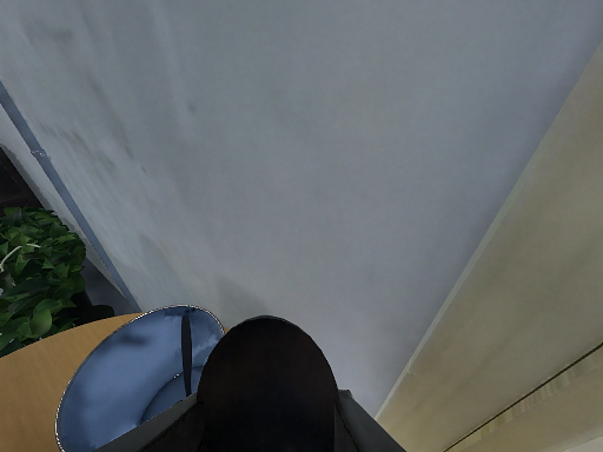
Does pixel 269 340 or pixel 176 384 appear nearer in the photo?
pixel 269 340

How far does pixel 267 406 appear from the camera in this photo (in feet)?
0.208

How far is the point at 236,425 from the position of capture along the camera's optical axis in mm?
61

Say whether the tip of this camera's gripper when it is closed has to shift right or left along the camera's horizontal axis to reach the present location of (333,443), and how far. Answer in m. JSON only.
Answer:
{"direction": "right", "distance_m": 0.017}

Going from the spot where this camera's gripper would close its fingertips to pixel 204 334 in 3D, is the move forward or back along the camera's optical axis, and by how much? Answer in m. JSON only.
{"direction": "forward", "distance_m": 0.219}

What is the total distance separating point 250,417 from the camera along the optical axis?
0.063 meters

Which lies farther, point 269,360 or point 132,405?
point 132,405

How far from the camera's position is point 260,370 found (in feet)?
0.202

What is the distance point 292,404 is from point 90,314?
1.315 meters

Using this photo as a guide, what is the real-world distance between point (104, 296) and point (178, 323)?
5.009 feet

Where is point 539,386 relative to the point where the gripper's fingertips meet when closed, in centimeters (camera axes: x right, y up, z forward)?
(13.3, -3.1, 5.3)

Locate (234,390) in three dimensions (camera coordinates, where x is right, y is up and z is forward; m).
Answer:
(-0.018, -0.045, 0.061)

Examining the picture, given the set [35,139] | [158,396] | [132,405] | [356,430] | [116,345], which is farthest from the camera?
[35,139]

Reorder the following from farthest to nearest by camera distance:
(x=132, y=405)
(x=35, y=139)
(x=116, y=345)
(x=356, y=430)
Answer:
(x=35, y=139), (x=132, y=405), (x=116, y=345), (x=356, y=430)

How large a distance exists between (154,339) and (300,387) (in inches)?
11.13

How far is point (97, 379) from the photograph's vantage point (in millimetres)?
214

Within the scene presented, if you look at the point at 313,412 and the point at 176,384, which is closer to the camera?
the point at 313,412

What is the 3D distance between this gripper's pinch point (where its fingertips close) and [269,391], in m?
0.006

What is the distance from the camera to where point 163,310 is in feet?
0.818

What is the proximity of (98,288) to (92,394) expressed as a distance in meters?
1.605

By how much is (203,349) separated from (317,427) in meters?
0.302

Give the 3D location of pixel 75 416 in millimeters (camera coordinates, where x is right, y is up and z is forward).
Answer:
(-189, -159, 185)

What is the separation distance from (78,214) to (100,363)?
846 millimetres

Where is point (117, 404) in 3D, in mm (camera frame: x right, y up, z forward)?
(-198, -192, 238)

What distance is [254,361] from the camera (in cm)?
6.1

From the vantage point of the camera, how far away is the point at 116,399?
0.776 feet

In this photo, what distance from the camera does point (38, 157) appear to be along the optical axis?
66.9cm
